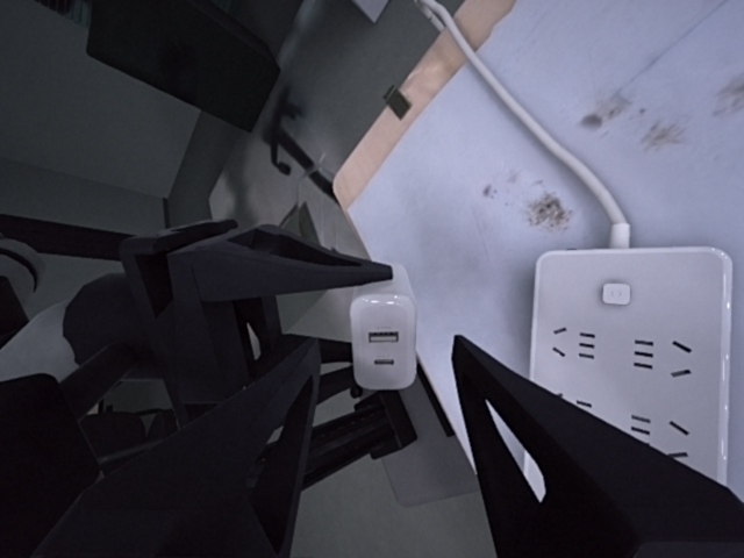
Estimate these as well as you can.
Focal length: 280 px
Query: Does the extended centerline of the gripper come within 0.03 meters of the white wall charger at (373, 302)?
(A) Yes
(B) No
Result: A
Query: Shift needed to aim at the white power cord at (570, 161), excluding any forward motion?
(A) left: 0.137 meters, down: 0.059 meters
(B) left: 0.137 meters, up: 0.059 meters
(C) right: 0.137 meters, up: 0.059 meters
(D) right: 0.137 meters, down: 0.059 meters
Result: C
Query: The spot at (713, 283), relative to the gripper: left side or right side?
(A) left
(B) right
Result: B
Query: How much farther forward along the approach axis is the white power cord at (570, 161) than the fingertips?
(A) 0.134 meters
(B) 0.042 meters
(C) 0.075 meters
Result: A
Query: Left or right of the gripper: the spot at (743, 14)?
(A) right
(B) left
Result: A
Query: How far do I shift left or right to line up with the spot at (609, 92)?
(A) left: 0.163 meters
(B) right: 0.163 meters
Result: B
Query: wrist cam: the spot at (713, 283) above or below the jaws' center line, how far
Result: up: 0.011 meters
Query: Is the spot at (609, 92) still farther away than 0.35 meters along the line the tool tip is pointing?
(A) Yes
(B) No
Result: B
